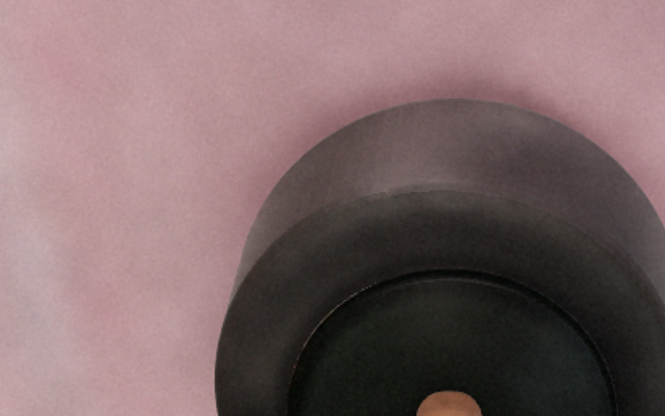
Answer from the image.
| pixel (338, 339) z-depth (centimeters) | 17 |
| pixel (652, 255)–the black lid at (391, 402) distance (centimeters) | 6 |
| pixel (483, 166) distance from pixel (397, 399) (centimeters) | 4 |
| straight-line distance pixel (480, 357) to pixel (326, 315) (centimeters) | 3 |
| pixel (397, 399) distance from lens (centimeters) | 16 |
